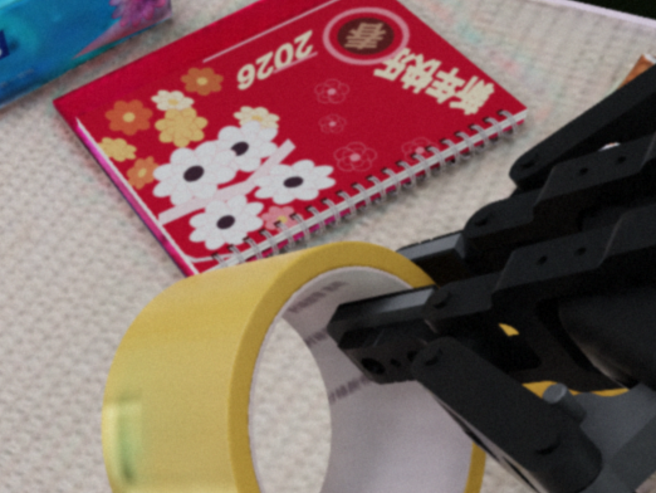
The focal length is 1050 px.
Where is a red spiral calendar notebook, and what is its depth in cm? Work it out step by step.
Position in the image: (238, 98)
Edge pixels: (124, 197), (447, 41)
Size in the image = √((447 − 124)² + (197 − 41)²) = 359 px
Real size ≈ 20.9 cm
Depth = focal length × real size / size in the image = 1050 × 20.9 / 359 = 61.1 cm
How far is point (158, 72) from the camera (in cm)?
62.5
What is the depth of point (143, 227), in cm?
56.8
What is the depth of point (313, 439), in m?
0.486
